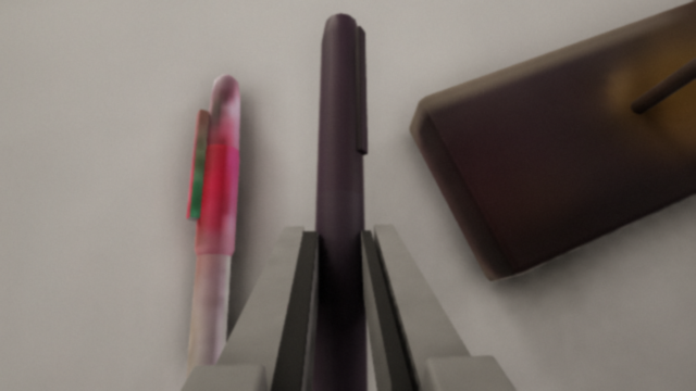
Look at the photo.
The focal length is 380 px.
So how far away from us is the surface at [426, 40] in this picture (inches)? 5.8 in.
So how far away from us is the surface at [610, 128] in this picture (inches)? 4.4 in.
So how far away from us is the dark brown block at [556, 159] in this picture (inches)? 4.2 in.
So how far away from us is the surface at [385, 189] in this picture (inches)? 5.0 in.
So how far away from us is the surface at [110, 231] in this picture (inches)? 4.7 in.
